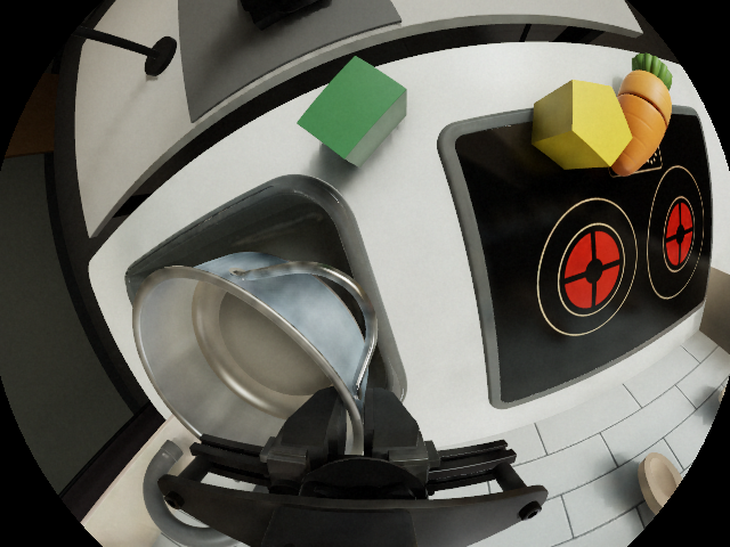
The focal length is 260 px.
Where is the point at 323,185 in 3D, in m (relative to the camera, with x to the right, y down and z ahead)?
(-0.021, -0.045, 0.128)

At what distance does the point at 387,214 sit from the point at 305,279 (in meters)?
0.057

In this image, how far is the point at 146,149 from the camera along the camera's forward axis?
268 mm

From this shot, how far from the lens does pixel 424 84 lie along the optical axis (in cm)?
10.9

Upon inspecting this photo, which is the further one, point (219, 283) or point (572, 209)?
point (572, 209)

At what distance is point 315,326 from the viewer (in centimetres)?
8.4

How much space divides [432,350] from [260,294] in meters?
0.114

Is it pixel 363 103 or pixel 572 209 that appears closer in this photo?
pixel 363 103

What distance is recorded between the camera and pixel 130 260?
6.91 inches

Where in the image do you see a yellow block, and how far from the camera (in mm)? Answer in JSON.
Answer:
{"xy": [568, 114], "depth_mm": 69}

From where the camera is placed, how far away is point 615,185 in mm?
100

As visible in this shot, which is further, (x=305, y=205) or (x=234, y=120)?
(x=234, y=120)

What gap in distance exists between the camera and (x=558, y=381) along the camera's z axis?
144 mm

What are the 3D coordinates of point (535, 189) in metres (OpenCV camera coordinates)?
(0.090, -0.044, 0.113)

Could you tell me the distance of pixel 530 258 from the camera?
0.407 ft

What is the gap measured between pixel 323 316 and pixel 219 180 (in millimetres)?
117

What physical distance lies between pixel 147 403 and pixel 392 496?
5.726 feet

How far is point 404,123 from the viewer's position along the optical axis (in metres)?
0.117

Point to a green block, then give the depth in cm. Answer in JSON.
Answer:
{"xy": [375, 97], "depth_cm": 8.3}
